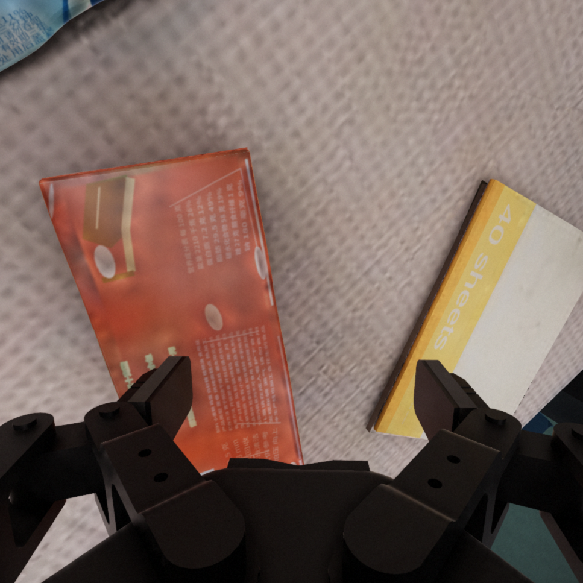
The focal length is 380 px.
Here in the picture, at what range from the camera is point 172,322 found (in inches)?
7.22

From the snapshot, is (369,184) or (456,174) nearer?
(369,184)

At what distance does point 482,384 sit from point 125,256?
11.96 inches

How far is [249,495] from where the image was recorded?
7.4 centimetres

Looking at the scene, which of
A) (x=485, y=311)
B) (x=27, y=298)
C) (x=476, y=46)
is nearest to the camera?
(x=27, y=298)

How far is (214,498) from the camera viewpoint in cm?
6.2

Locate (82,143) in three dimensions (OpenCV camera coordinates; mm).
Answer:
(-104, -74, 194)

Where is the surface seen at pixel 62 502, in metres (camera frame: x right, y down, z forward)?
(-0.060, 0.055, 0.101)

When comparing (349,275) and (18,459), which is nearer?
(18,459)

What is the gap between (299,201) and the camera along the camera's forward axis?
24.1 cm

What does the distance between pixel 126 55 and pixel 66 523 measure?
0.28 meters

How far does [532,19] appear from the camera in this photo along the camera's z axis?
0.26m

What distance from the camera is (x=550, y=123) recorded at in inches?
11.29

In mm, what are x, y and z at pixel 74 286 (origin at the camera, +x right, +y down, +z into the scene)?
(-119, -3, 213)

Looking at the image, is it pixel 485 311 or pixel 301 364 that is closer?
pixel 301 364

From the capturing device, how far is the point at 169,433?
125 mm

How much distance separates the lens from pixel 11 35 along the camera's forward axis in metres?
0.16

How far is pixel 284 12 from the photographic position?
20.6 cm

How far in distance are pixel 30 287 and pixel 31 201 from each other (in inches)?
1.79

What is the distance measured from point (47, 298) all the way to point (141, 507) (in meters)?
0.18

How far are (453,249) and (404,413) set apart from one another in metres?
0.14

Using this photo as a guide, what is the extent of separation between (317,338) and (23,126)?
0.675 feet

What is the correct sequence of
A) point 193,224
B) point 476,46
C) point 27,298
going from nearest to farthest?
point 193,224 → point 27,298 → point 476,46
